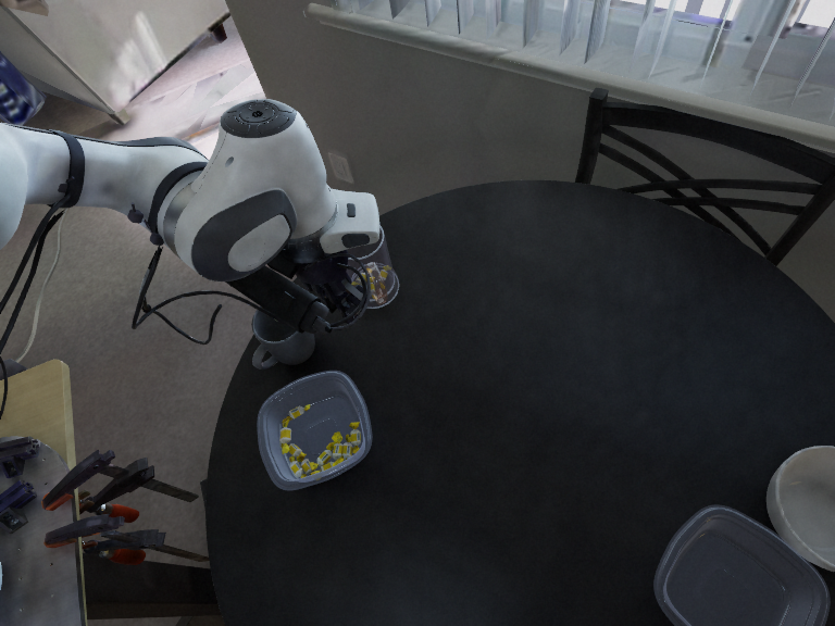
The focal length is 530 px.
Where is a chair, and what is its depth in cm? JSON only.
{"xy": [711, 132], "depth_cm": 100.4}
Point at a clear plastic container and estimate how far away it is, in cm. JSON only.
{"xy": [336, 391], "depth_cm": 89.9}
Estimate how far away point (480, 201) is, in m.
1.090
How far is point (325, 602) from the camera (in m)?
0.746
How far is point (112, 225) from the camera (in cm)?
221.4
